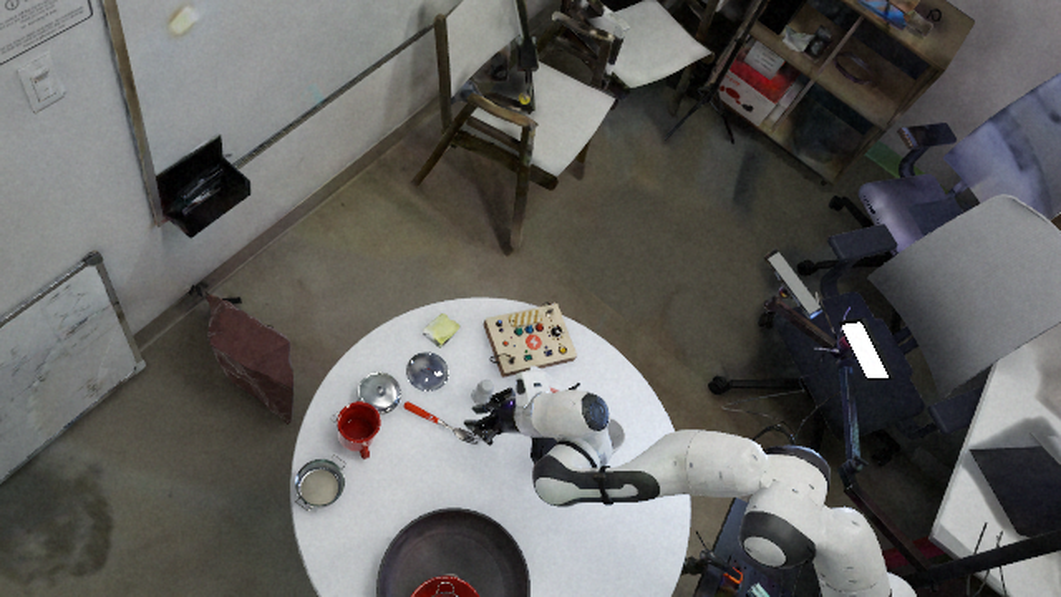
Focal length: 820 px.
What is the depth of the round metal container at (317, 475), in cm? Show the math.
Real span ≈ 10.5 cm
Opposite edges: (319, 459), (319, 509)
Span in the image = 509 - 459 = 50 px
Depth = focal length × real span / span in the image = 820 × 10.5 / 50 = 172.2 cm
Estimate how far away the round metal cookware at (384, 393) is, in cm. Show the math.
Real span ≈ 9.5 cm
Opposite edges: (362, 379), (398, 402)
Span in the image = √((398 - 362)² + (402 - 379)²) = 43 px
Depth = focal length × real span / span in the image = 820 × 9.5 / 43 = 181.2 cm
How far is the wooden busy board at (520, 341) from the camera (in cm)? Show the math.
Real span ≈ 19.6 cm
Opposite edges: (492, 349), (566, 330)
Span in the image = √((566 - 492)² + (349 - 330)²) = 76 px
Depth = focal length × real span / span in the image = 820 × 19.6 / 76 = 211.5 cm
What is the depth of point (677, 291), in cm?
313.0
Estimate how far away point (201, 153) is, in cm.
205.1
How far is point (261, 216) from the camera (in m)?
2.596
